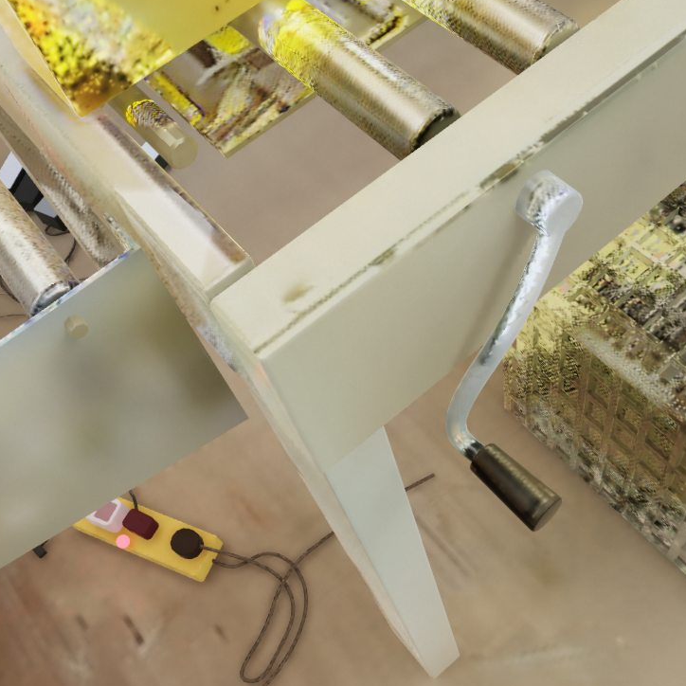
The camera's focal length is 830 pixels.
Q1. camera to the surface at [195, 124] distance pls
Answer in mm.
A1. 576

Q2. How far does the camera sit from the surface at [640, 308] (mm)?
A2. 775

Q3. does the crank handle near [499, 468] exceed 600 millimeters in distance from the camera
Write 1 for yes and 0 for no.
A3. 0

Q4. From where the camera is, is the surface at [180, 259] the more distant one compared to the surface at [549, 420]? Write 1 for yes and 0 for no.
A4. 0

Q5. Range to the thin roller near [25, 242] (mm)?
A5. 360

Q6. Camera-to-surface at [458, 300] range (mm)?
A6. 372

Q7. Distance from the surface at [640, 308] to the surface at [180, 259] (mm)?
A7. 552

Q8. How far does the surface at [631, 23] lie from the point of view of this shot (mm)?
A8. 364

